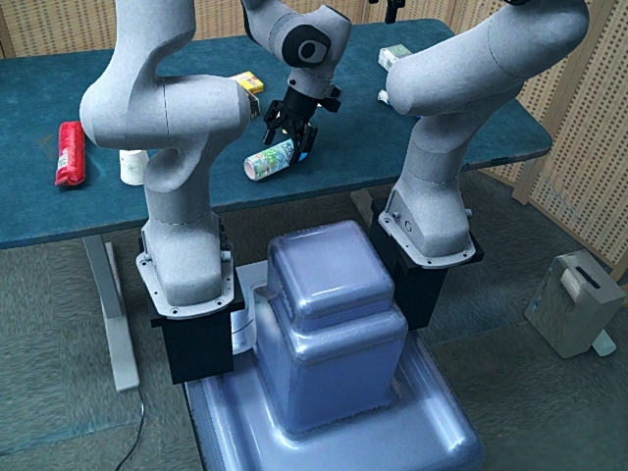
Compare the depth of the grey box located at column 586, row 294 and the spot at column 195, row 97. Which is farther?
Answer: the grey box located at column 586, row 294
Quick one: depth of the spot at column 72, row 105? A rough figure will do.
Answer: 5 feet
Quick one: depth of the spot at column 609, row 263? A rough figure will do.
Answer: 7 feet
